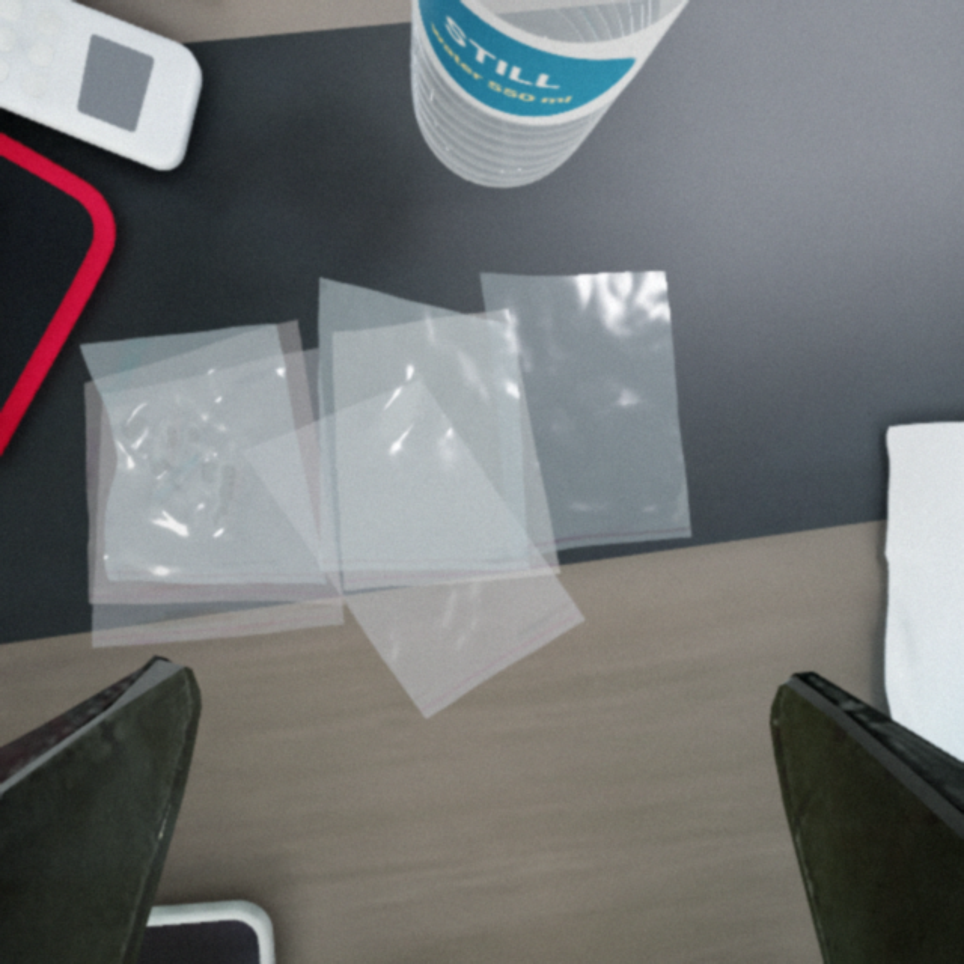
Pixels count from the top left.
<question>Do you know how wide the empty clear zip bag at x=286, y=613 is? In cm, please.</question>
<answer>approx. 1.4 cm</answer>
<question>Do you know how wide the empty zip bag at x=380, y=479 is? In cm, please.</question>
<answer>approx. 6.4 cm</answer>
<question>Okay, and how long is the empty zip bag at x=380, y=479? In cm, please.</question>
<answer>approx. 9.5 cm</answer>
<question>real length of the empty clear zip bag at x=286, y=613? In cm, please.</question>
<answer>approx. 9.0 cm</answer>
